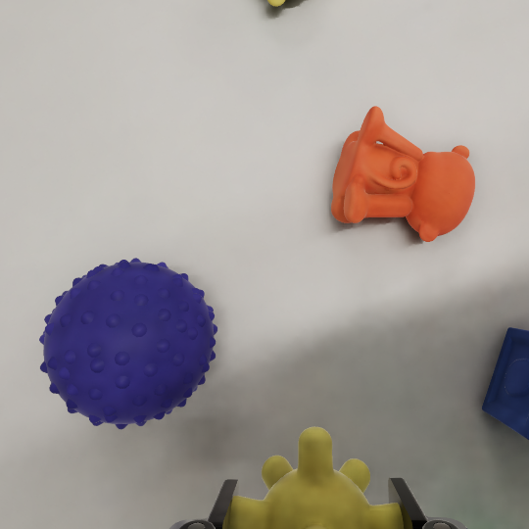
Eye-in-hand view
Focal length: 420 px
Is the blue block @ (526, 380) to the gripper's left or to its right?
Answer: Going by the photo, right.
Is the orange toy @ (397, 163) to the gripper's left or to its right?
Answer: Going by the photo, right.
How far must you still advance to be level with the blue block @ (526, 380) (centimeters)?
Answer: Approximately 4.2 cm.
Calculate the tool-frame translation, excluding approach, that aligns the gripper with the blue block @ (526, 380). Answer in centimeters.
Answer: Go 11.6 cm right and 4.1 cm up.
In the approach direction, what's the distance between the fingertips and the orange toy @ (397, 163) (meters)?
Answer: The orange toy @ (397, 163): 0.038 m.
